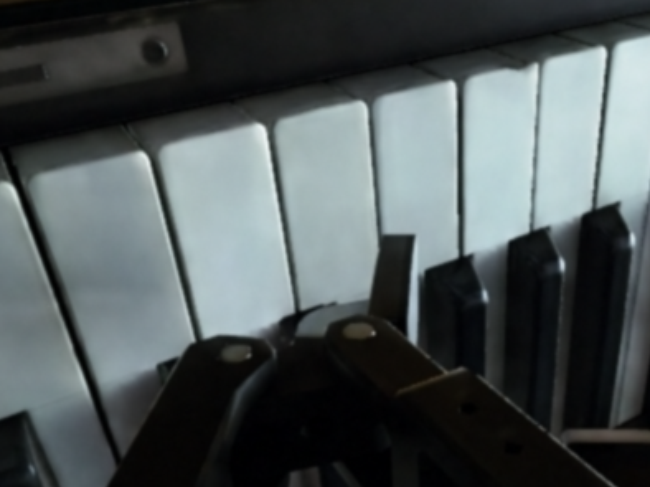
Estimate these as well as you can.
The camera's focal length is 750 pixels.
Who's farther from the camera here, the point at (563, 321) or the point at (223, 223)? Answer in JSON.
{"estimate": "point at (563, 321)"}
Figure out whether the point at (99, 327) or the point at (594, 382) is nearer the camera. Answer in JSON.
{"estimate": "point at (99, 327)"}
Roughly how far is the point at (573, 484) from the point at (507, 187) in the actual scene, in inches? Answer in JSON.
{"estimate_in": 5.0}
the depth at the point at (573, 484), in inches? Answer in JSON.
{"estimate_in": 3.0}
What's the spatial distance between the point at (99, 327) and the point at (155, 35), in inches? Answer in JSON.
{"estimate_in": 2.4}
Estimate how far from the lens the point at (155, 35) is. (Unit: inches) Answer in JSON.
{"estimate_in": 6.5}
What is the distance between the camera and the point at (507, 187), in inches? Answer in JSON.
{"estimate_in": 7.7}
